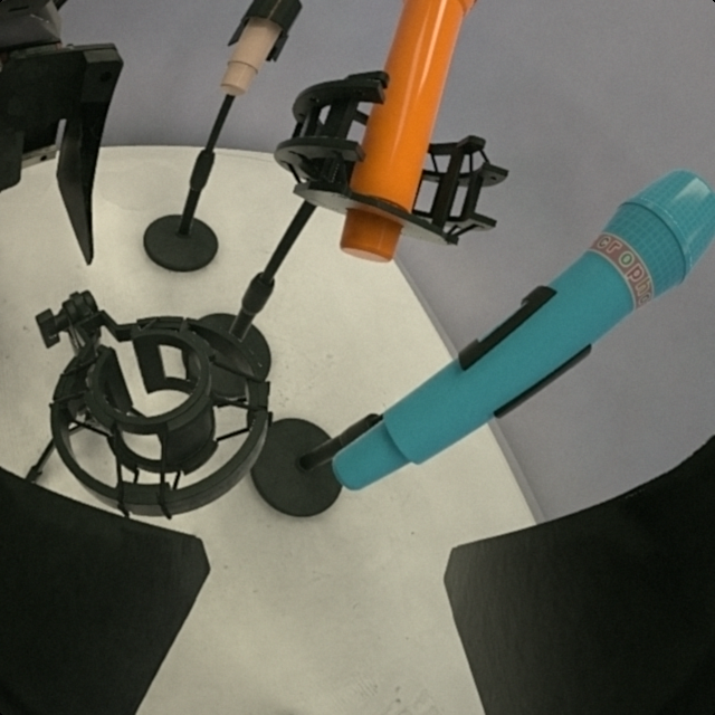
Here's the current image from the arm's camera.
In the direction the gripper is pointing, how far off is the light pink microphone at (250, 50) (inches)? Estimated 6.6 inches.
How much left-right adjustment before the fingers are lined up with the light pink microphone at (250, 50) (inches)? Something like 3.1 inches to the left.
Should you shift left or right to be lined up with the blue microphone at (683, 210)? Right, that's it.
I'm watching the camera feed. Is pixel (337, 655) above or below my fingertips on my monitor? In the image, pixel (337, 655) is below the fingertips.
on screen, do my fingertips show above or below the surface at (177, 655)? In the image, the fingertips are above the surface at (177, 655).
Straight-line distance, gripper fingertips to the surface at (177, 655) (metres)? It measures 0.305 metres.
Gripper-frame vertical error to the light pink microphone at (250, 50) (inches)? In the gripper's frame, the vertical correction needed to align with the light pink microphone at (250, 50) is 10.7 inches up.
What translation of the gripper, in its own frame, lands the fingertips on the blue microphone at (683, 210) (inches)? Shift 5.8 inches to the right, 4.0 inches up and 1.4 inches forward.
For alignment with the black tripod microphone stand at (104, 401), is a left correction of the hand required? yep
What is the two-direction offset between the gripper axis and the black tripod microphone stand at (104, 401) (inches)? The in-plane displacement from the gripper axis to the black tripod microphone stand at (104, 401) amounts to 3.2 inches to the left and 0.9 inches up.
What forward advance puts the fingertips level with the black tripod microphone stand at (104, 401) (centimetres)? About 3.2 centimetres, forward only.
